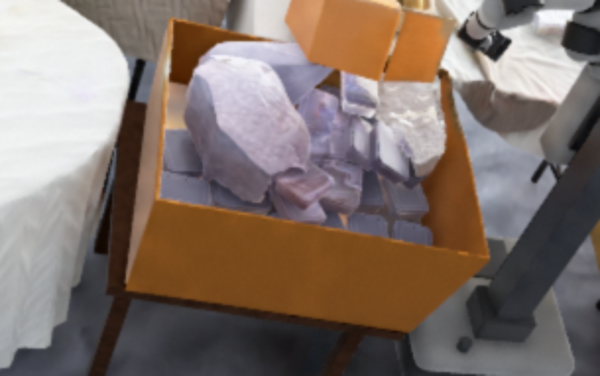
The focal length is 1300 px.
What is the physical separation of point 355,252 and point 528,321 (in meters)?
0.90

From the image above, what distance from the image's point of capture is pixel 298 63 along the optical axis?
299.0cm

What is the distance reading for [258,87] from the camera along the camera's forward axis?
286.9 cm

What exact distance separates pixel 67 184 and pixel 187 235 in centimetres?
28.2

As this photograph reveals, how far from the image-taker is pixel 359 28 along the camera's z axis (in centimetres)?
294.8

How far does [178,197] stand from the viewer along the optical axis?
9.420 feet

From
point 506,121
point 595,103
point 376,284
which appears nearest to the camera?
point 376,284

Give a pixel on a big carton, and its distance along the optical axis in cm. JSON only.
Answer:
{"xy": [252, 258], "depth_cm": 278.0}

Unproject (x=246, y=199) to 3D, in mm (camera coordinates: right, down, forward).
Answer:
(-119, 27, 2918)

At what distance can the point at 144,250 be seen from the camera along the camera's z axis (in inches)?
108.18

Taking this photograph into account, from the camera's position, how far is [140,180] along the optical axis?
300.0cm

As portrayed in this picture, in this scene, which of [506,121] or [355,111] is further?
[506,121]

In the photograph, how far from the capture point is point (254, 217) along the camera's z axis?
2.68 m

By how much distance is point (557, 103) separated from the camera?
3.34 meters

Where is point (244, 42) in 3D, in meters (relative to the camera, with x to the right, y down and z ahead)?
(-0.128, -0.340, 3.047)

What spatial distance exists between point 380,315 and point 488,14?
2.356ft

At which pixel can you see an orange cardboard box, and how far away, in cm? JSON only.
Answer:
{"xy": [341, 32], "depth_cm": 294.8}

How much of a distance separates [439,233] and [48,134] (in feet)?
3.02

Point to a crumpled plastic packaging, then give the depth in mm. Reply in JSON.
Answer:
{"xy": [416, 146], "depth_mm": 3062}
